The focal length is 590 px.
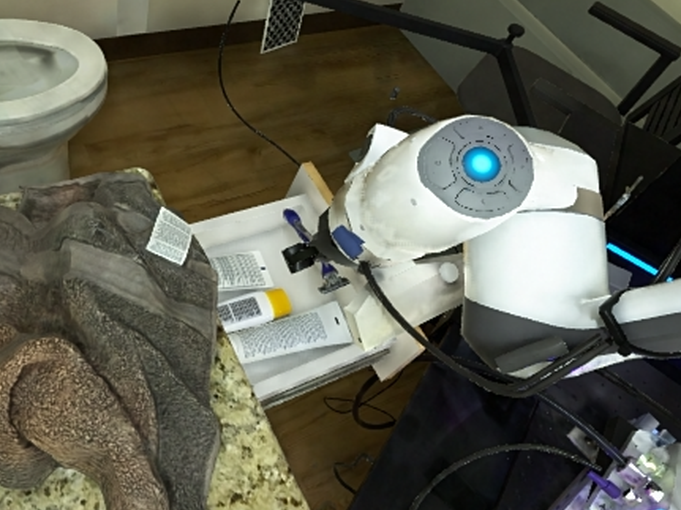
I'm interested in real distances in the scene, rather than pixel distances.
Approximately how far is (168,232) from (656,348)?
0.432 m

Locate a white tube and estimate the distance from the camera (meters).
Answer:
(331,324), 0.810 meters

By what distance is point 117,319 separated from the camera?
0.530 meters

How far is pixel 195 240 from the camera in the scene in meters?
0.659

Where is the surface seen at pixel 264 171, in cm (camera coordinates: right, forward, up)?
(-26.3, 189.7, 27.8)

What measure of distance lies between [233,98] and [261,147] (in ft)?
0.775

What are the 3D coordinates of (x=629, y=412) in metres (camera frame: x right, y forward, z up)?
(0.372, 0.919, -0.207)

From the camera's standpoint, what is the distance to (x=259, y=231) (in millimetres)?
863

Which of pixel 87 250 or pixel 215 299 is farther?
pixel 215 299

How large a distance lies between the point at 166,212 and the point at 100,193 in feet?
0.250

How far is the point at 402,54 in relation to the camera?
2.518 metres

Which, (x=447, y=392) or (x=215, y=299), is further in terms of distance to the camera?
(x=447, y=392)

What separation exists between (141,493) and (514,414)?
0.557 metres

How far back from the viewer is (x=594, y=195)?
46.8 centimetres

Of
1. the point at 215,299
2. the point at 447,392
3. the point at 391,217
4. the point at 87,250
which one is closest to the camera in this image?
the point at 391,217

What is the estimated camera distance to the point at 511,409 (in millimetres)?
863

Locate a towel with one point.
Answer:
(26, 324)

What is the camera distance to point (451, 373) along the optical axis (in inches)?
33.73

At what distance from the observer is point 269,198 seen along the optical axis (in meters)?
1.845
